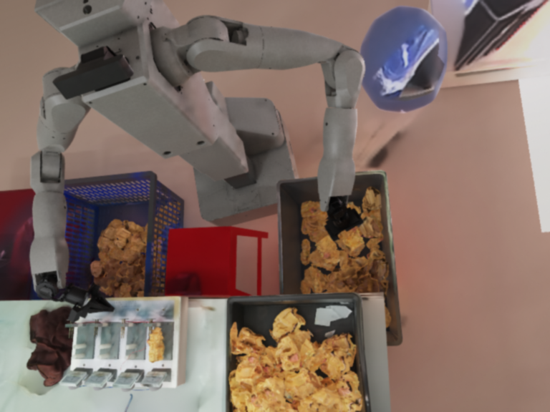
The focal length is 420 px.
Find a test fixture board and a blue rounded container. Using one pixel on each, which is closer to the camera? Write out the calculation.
Test fixture board: at (92, 347), depth: about 142.0 cm
Blue rounded container: at (396, 75), depth: about 192.1 cm
Comparison: 142.0 < 192.1
Closer: test fixture board
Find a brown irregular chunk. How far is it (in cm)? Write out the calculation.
Pixel: (344, 273)
Edge pixels: (328, 280), (356, 272)
Size in pixels = sqrt((356 - 328)^2 + (280 - 272)^2) = 29 px
Real size: about 11.0 cm
Distance = focal length * real size / size in pixels = 420 * 11.0 / 29 = 159.3 cm
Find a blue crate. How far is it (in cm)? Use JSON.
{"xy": [131, 213], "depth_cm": 243.4}
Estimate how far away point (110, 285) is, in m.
2.306
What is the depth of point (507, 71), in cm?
202.8
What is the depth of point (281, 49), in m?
1.139
